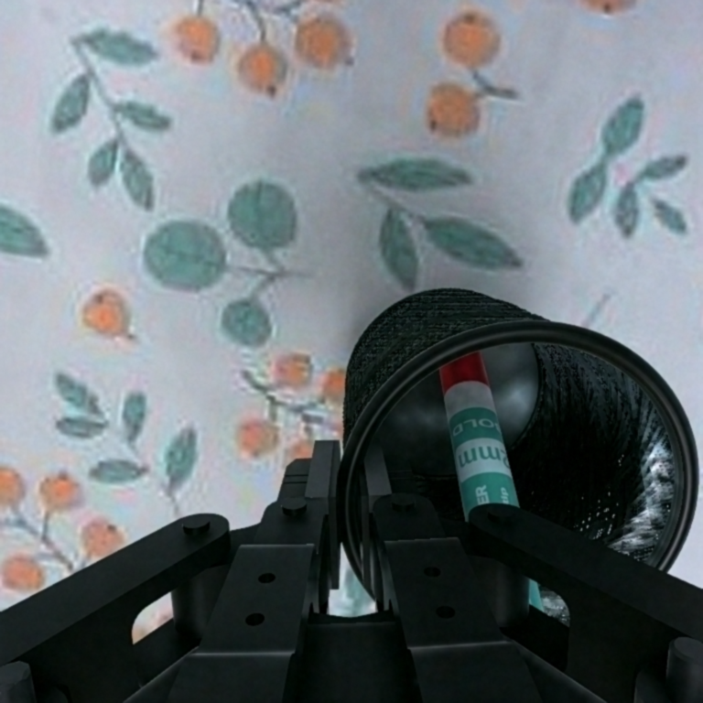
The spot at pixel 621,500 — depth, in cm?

~16.8 centimetres

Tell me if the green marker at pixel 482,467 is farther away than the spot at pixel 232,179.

No

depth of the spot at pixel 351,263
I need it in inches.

~10.2 inches

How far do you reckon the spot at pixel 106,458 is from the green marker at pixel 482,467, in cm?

~18.7 centimetres

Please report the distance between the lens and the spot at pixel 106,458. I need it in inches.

~10.7 inches

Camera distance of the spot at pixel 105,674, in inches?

~3.5 inches

